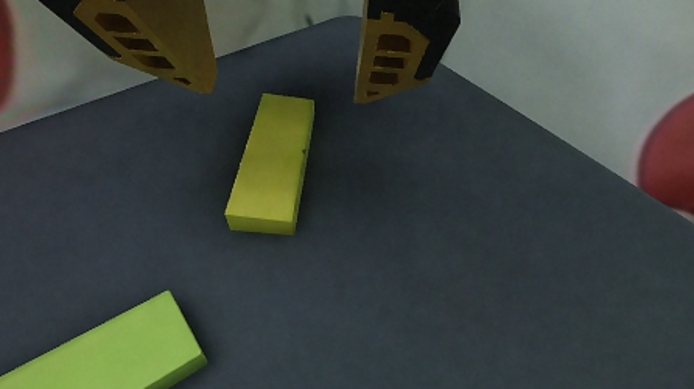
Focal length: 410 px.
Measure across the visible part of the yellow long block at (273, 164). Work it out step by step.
True size ≈ 3.2 cm
Opposite edges: (241, 159), (304, 170)
Apparent size = √((304 − 241)² + (170 − 159)²) = 64 px
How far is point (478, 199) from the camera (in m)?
0.219
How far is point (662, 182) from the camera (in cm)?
25.2
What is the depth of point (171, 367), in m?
0.138
